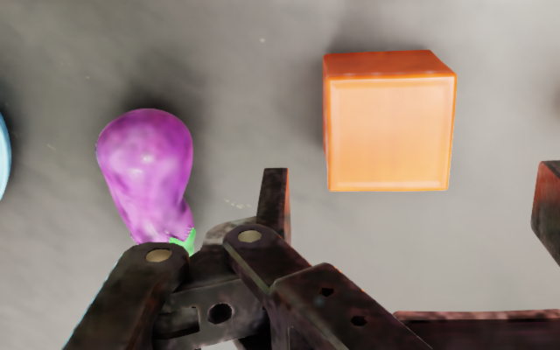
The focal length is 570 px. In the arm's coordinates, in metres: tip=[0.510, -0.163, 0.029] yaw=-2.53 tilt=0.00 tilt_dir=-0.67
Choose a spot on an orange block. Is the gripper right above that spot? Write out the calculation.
Orange block: at (372, 103)
Going straight down, the gripper lands at: (385, 131)
Error right in the image: about -0.006 m
Error up in the image: about 0.011 m
Image right, in the arm's axes = (cos(yaw), sin(yaw)) = (cos(-2.53), sin(-2.53)) = (-0.819, -0.574)
Image up, in the arm's axes = (-sin(yaw), cos(yaw)) = (0.574, -0.819)
Move = error right * image right + error up * image up = -0.006 * (-0.819, -0.574) + 0.011 * (0.574, -0.819) = (0.011, -0.006) m
Target = tip + move = (0.510, -0.163) + (0.011, -0.006) = (0.521, -0.169) m
Distance to move = sqrt(0.011^2 + (-0.006)^2) = 0.013 m
Lined up (within 0.02 m)? 0.013 < 0.02, so yes
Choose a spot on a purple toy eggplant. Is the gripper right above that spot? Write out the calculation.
Purple toy eggplant: at (154, 193)
Going straight down, the gripper lands at: (385, 131)
Error right in the image: about -0.094 m
Error up in the image: about -0.028 m
Image right, in the arm's axes = (cos(yaw), sin(yaw)) = (cos(-2.53), sin(-2.53)) = (-0.819, -0.574)
Image up, in the arm's axes = (-sin(yaw), cos(yaw)) = (0.574, -0.819)
Move = error right * image right + error up * image up = -0.094 * (-0.819, -0.574) + (-0.028) * (0.574, -0.819) = (0.061, 0.077) m
Target = tip + move = (0.510, -0.163) + (0.061, 0.077) = (0.571, -0.086) m
Distance to move = sqrt(0.061^2 + 0.077^2) = 0.098 m
Lined up (within 0.02 m)? 0.098 >= 0.02, so no
